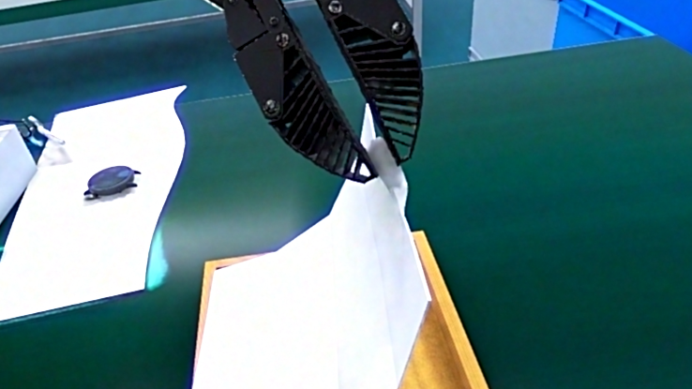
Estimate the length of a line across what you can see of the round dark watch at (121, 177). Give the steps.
Physical span ~ 5.4 cm
Opposite edges: (87, 186), (141, 173)
Apparent span = sqrt((141 - 87)**2 + (186 - 173)**2) = 56 px
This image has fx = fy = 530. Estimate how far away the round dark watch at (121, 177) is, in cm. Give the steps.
Depth = focal length * physical span / apparent span = 530 * 5.4 / 56 = 51.1 cm
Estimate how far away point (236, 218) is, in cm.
47.4
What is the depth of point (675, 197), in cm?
41.7
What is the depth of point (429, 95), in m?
0.61
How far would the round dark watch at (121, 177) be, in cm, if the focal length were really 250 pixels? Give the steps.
Depth = focal length * physical span / apparent span = 250 * 5.4 / 56 = 24.1 cm
